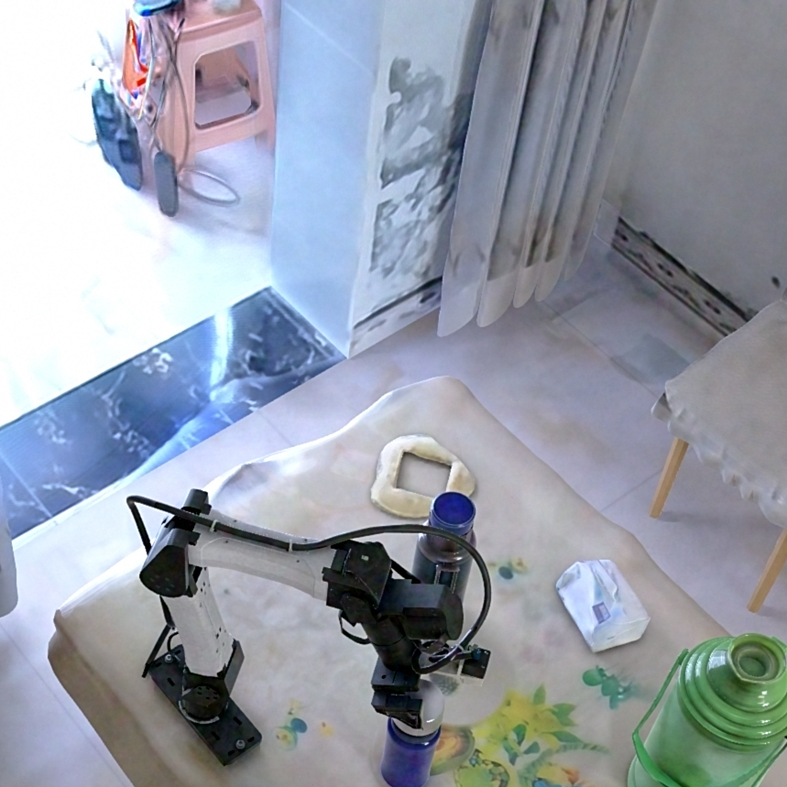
Query: Judging from the image, how far is the white tissue pack seen at (614, 602) from the green thermos seen at (702, 771)?
Result: ~1.2 feet.
Query: Tell me the distance from the camera to the white tissue pack seen at (614, 602).
Result: ~7.7 feet.
Query: Does the white tissue pack seen at (614, 602) have a width larger than 0.43 feet? Reply YES or NO.
Result: NO.
Query: How long would the white tissue pack seen at (614, 602) be if I held it up to a ruler?
Result: ~0.5 feet.
